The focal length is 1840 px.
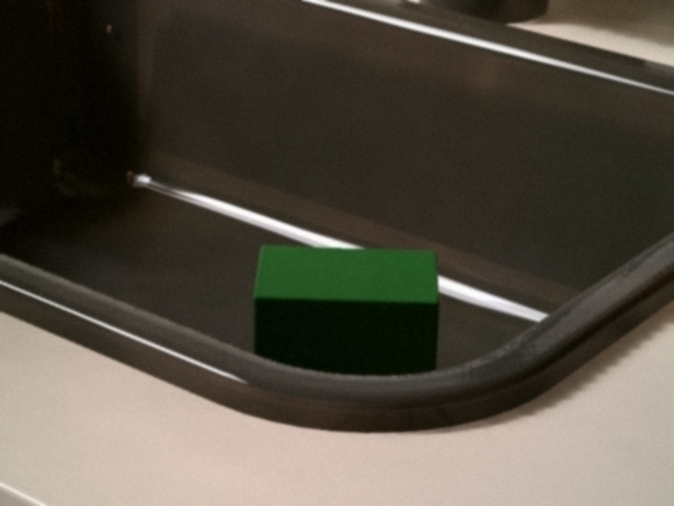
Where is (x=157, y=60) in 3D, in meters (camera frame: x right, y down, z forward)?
(-0.050, -0.054, 0.512)

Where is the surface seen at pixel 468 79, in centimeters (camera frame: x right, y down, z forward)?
(3.2, -4.3, 45.2)

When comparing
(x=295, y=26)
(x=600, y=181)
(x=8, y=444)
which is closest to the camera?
(x=8, y=444)

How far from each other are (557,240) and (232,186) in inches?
4.02

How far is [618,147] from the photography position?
43.0cm

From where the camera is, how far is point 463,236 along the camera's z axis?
1.509ft

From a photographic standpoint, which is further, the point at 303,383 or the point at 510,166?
the point at 510,166

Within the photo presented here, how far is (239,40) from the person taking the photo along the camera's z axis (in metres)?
0.493

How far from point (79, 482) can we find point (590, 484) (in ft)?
0.251

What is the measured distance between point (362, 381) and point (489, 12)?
0.661 feet

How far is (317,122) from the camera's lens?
0.482 metres

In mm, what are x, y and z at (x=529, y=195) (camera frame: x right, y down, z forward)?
(47, -14, 447)

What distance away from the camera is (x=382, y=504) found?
0.270 m

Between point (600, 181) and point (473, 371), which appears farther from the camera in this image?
point (600, 181)

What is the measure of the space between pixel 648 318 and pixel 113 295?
0.586 feet

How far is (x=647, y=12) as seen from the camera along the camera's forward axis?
485mm

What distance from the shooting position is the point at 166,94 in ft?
1.680

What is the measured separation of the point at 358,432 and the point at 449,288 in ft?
0.580

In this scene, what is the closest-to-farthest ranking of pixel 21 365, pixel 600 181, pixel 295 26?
1. pixel 21 365
2. pixel 600 181
3. pixel 295 26

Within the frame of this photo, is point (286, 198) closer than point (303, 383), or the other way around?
point (303, 383)

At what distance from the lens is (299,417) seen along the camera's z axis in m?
0.288

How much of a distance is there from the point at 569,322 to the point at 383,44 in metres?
0.170

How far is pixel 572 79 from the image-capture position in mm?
435
